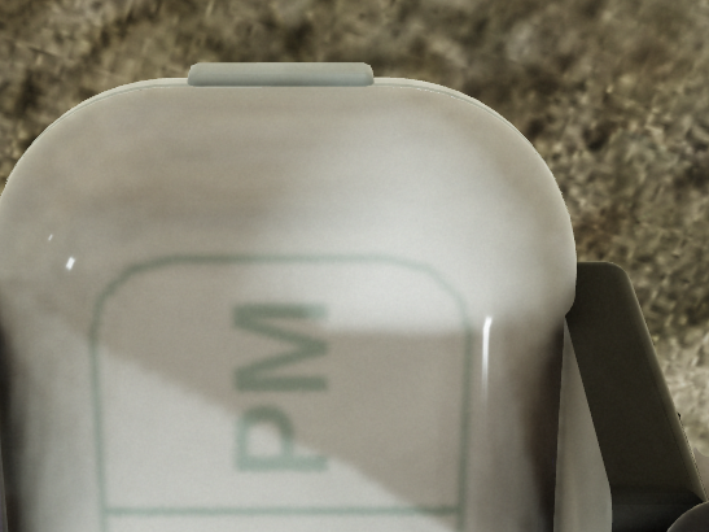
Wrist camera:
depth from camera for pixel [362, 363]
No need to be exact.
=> ~12 cm
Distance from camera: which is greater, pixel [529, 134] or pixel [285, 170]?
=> pixel [529, 134]
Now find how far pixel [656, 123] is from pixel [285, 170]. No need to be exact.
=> ~15 cm
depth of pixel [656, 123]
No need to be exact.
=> ~25 cm
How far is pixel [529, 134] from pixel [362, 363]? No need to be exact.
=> ~14 cm
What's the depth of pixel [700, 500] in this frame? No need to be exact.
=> ~10 cm
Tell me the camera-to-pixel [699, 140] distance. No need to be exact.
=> ~26 cm
